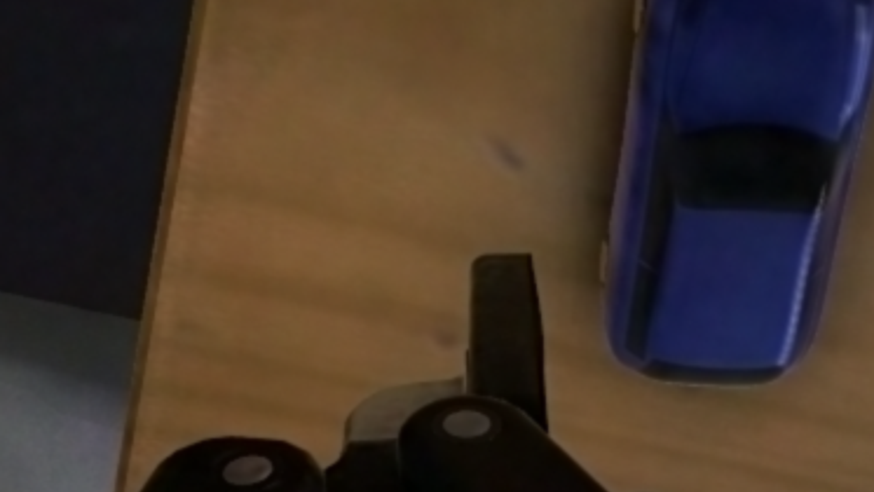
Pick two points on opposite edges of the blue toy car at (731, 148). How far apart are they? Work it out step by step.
Actual size ≈ 3.2 cm
Endpoints: (623, 133), (854, 165)
Apparent size = √((854 - 623)² + (165 - 133)²) = 233 px
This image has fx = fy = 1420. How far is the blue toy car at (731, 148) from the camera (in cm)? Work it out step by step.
Distance = focal length × actual size / apparent size = 1420 × 3.2 / 233 = 19.5 cm
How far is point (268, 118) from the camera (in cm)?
20.9
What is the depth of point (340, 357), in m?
0.234
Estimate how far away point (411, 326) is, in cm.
23.0
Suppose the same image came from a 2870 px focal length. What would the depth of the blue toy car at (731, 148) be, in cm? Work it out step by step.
Distance = focal length × actual size / apparent size = 2870 × 3.2 / 233 = 39.4 cm
